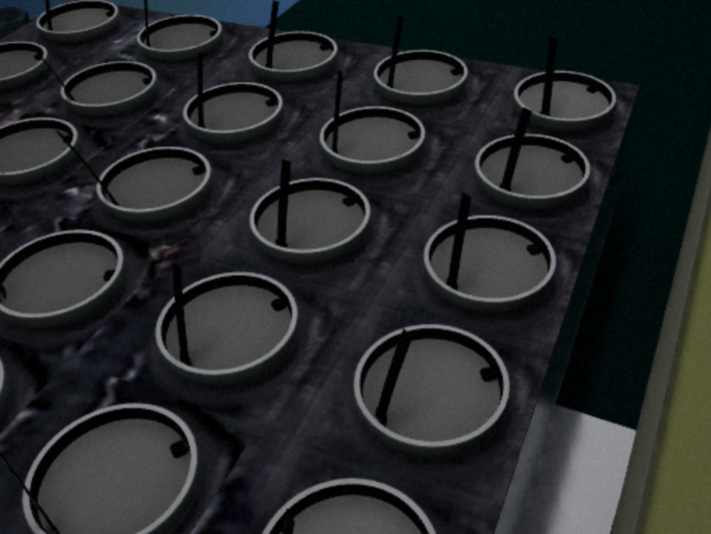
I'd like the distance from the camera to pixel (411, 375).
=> Approx. 237 mm
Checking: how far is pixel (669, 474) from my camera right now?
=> Approx. 113 mm
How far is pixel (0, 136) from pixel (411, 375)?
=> Approx. 241 mm
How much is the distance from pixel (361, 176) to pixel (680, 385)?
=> Approx. 216 mm
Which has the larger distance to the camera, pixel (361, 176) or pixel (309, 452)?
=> Pixel (361, 176)
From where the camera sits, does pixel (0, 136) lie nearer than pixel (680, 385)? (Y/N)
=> N
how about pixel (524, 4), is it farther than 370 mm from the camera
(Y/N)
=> Y
